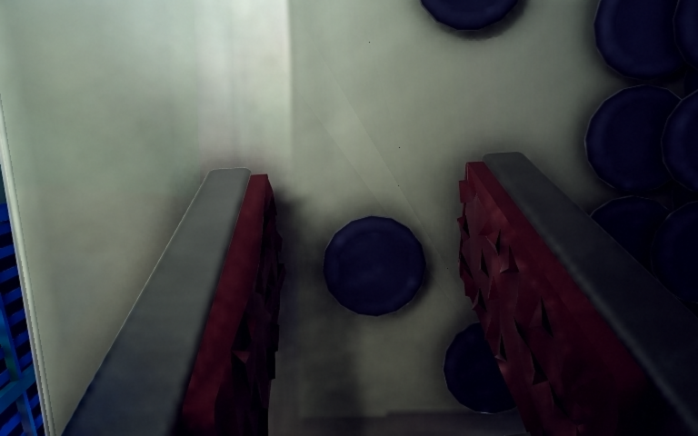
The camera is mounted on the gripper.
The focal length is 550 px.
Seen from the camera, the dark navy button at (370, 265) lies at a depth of 7.9 centimeters.
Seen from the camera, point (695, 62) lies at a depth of 7.1 centimeters.
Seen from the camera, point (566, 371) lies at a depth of 4.0 centimeters.
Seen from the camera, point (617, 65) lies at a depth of 7.4 centimeters.
